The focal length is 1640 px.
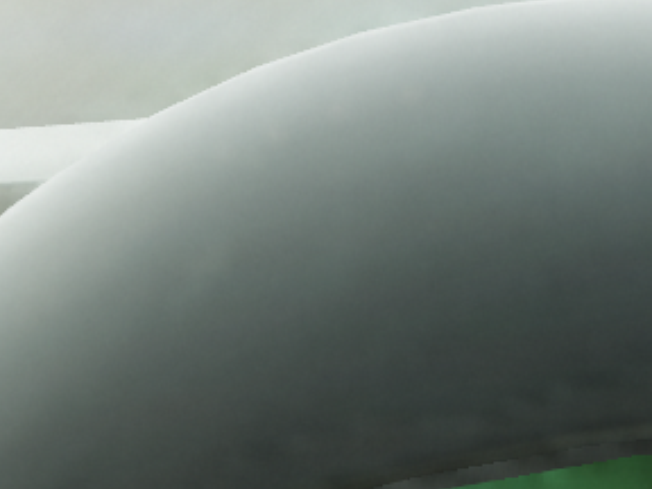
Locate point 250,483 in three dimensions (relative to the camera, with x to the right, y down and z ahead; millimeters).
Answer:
(-4, 12, 80)

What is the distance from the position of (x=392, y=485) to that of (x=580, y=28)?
4.8cm

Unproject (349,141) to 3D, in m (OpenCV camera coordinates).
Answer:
(0.001, -0.006, 0.103)

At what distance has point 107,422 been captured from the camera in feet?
0.286

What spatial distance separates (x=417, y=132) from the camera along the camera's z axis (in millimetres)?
102

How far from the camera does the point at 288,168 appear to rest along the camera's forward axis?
0.103 metres

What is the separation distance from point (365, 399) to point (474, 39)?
0.137 ft

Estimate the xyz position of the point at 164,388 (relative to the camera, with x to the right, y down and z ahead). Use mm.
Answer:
(-9, 8, 87)

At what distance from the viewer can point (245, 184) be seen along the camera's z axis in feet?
0.337

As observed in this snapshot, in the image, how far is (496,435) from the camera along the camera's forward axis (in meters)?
0.078

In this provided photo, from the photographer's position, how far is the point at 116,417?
0.286ft

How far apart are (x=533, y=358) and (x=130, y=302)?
26 mm

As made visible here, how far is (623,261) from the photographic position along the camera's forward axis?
86mm

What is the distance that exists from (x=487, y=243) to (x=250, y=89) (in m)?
0.037

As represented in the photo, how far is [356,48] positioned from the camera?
0.123 meters

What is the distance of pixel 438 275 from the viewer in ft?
0.288
